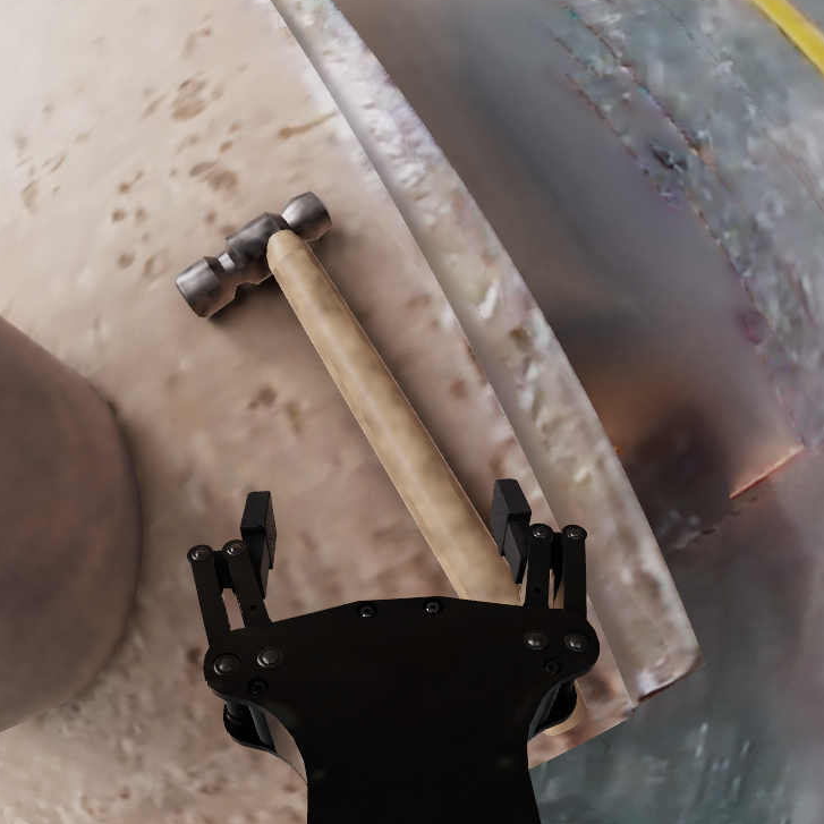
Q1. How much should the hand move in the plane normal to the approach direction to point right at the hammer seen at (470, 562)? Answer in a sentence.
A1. To line the gripper up with the hammer seen at (470, 562), it should move 1.7 inches right and 2.4 inches down.

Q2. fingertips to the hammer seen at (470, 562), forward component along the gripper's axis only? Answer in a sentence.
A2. Only counting the approach direction, the hammer seen at (470, 562) is forward of the fingertip plane by 1.3 inches.

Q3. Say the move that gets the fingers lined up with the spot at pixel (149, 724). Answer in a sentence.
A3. To face the spot at pixel (149, 724) head-on, the hand should translate 4.8 inches left and 6.4 inches down.

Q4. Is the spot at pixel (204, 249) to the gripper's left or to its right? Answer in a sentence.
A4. The lateral correction needed for the spot at pixel (204, 249) is to the left.

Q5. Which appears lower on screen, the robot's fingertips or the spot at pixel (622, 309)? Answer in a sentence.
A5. In the picture, the robot's fingertips appear lower than the spot at pixel (622, 309).

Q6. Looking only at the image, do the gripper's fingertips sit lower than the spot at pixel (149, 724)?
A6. No.

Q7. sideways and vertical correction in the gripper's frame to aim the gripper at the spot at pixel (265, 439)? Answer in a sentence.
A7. To line the gripper up with the spot at pixel (265, 439) in its own frame, it should move 2.1 inches left and 1.7 inches down.

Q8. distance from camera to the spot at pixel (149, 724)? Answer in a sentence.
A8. In camera coordinates, the spot at pixel (149, 724) has a depth of 10.4 inches.

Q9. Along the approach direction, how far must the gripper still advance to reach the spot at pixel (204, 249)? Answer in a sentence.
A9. In the gripper's forward direction, the gap from the tips to the spot at pixel (204, 249) measures 7.7 inches.

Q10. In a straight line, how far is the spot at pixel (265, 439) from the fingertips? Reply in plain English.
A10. Distance from the fingertips to the spot at pixel (265, 439): 5.1 inches.

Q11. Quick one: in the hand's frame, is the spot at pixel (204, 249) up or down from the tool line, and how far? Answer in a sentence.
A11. In the end effector frame, the vertical misalignment between the approach axis and the spot at pixel (204, 249) is 1.5 inches up.

